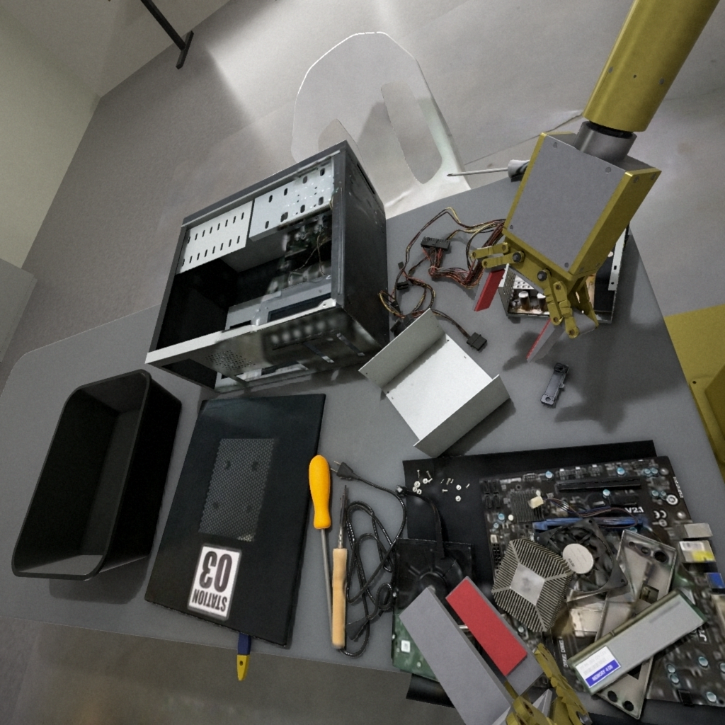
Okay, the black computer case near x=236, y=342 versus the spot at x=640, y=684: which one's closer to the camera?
The spot at x=640, y=684 is the nearer one.

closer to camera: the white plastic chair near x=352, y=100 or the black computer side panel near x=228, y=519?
The black computer side panel is nearer the lens.

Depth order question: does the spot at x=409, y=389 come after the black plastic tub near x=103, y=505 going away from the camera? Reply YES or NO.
NO

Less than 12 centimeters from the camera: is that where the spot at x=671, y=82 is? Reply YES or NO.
NO

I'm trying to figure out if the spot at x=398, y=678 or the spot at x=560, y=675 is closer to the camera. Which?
The spot at x=560, y=675 is closer.

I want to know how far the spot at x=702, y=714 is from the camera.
Roughly 36.0 centimeters.

